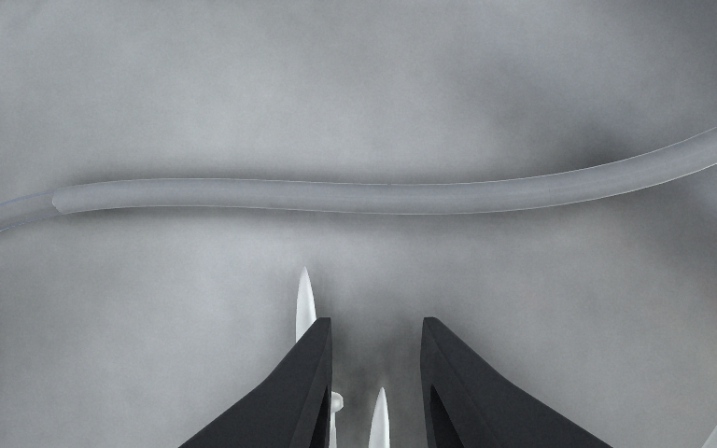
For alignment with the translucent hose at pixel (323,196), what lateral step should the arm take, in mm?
left by 12 millimeters

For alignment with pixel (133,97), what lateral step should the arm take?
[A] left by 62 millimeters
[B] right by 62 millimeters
A

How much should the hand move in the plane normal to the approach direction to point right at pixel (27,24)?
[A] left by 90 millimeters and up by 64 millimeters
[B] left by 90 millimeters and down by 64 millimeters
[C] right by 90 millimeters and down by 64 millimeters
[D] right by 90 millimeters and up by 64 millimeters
A

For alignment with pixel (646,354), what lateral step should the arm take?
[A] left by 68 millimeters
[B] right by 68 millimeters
B

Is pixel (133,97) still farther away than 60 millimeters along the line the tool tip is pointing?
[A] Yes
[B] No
B

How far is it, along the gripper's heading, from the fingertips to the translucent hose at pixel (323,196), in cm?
0.7 centimeters

